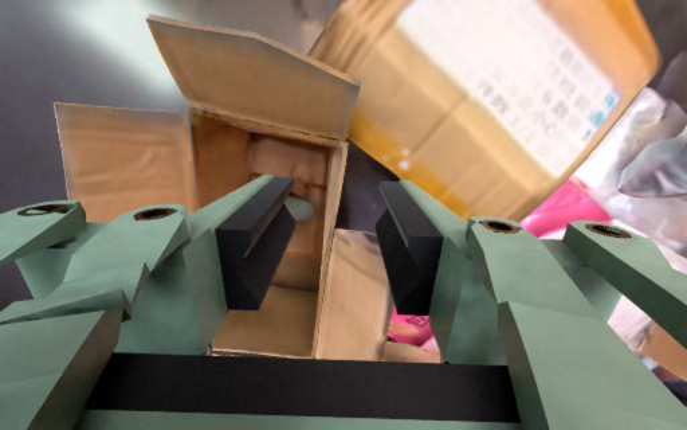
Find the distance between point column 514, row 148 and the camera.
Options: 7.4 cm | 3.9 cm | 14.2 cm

14.2 cm

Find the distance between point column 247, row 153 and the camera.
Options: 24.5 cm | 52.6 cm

24.5 cm

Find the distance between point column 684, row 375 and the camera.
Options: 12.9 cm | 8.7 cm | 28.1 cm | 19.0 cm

28.1 cm

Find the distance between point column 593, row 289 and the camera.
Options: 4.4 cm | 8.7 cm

4.4 cm

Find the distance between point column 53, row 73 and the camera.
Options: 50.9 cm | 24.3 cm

24.3 cm

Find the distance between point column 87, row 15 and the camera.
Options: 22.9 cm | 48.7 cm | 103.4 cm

22.9 cm

